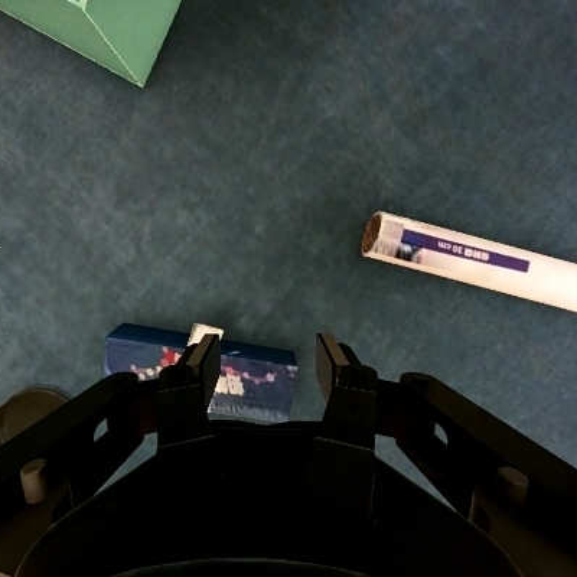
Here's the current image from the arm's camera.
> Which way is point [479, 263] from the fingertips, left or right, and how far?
right: 6.4 in
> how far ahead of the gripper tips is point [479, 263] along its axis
4.1 in
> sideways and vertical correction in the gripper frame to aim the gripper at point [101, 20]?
left: 3.9 in and up: 7.0 in
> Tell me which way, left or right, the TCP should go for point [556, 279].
right
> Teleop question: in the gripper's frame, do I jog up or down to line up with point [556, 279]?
up
